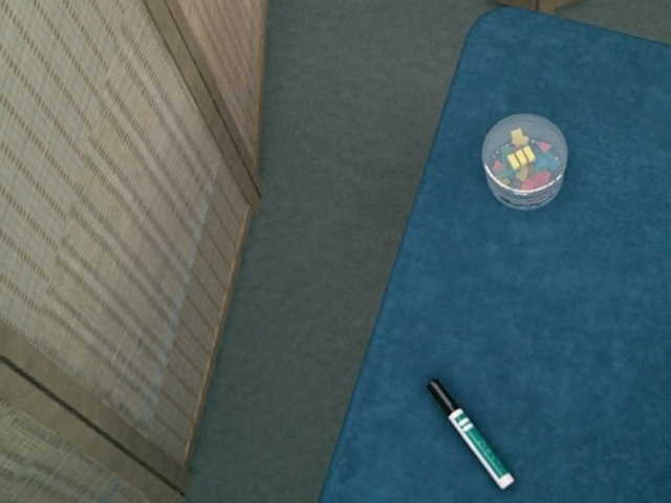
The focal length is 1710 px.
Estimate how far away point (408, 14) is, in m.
2.961
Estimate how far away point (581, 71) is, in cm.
205.2
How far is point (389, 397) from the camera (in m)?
1.956
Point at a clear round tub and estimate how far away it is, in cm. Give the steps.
Location: (517, 163)
Edge pixels: (525, 114), (525, 210)
Span in the image = 210 - 114 = 96 px
True span ≈ 11.5 cm
Depth = focal length × true span / span in the image = 1710 × 11.5 / 96 = 204.8 cm
